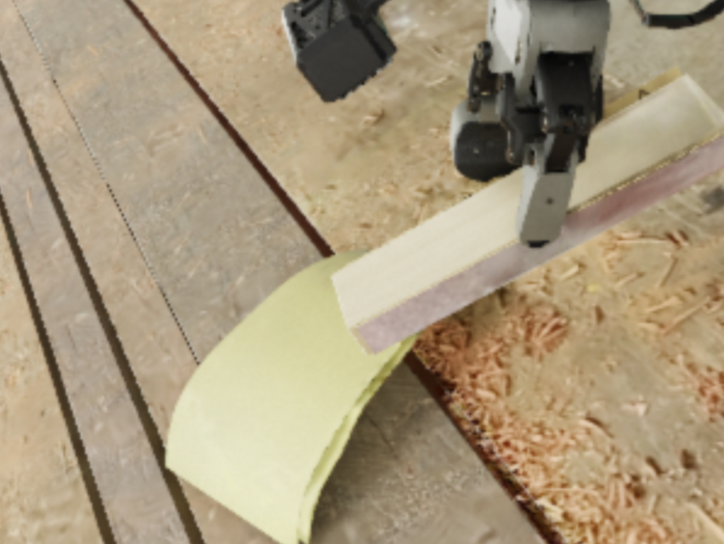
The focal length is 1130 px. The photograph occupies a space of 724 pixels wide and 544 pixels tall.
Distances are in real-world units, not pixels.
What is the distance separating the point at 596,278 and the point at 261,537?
0.840ft

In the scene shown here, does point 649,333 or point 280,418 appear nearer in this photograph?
point 649,333

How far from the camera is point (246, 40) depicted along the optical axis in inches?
45.21

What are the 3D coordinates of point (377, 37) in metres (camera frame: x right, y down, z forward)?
(0.007, -0.097, 0.473)

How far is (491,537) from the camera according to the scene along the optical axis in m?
0.583

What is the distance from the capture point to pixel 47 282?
991 mm

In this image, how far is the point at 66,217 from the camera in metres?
1.114

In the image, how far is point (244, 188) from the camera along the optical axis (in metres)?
0.946

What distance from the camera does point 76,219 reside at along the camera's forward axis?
3.476 feet

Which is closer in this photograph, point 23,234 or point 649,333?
point 649,333

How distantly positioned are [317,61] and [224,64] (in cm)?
68.2

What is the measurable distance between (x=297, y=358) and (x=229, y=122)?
413 millimetres

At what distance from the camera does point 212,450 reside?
70.4cm

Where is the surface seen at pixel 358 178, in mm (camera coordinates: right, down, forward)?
(-2, -72, 879)

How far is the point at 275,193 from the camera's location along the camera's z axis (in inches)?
36.84

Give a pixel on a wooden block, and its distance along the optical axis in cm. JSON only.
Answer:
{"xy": [438, 278], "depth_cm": 56.2}

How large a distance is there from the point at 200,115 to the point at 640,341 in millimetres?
574

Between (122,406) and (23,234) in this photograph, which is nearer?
(122,406)

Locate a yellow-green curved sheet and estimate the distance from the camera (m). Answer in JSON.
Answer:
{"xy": [287, 433], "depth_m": 0.663}
